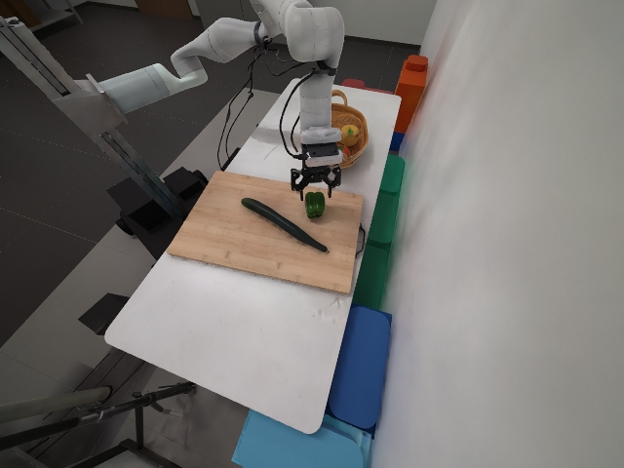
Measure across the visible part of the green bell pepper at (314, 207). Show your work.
Real size ≈ 8.0 cm
Opposite edges: (314, 193), (314, 218)
Size in the image = 218 - 193 = 25 px
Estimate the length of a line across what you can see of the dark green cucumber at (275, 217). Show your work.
Real size ≈ 33.8 cm
Opposite edges: (242, 197), (329, 252)
Size in the image = √((329 - 242)² + (252 - 197)²) = 103 px
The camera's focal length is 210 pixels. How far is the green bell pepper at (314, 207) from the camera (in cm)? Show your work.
Distance = focal length × real size / size in the image = 210 × 8.0 / 25 = 67.2 cm
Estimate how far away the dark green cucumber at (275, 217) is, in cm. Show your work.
Distance = focal length × real size / size in the image = 210 × 33.8 / 103 = 68.9 cm
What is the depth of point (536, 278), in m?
0.224
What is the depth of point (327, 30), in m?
0.368
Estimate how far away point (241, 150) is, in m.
0.903
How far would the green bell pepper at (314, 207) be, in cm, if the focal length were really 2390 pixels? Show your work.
Distance = focal length × real size / size in the image = 2390 × 8.0 / 25 = 764.8 cm
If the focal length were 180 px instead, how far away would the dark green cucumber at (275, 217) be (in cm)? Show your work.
Distance = focal length × real size / size in the image = 180 × 33.8 / 103 = 59.1 cm
